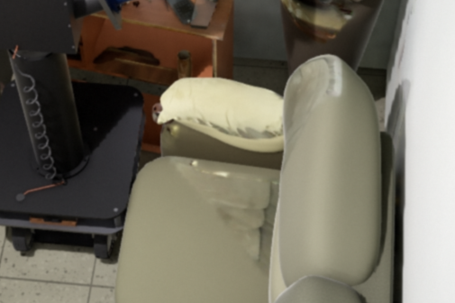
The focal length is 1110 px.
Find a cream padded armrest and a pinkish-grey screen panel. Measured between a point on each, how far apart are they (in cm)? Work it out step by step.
Cream padded armrest: at (183, 101), depth ~ 344.4 cm
Pinkish-grey screen panel: at (198, 18), depth ~ 339.6 cm
Offset in the image plane ~ 25.3 cm
Depth offset = 344.4 - 339.6 = 4.8 cm
Straight-line distance = sqrt(offset in the image plane**2 + depth offset**2) = sqrt(25.3**2 + 4.8**2) = 25.8 cm
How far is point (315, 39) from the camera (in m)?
3.575
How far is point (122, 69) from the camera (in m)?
3.669
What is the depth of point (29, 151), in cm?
363.6
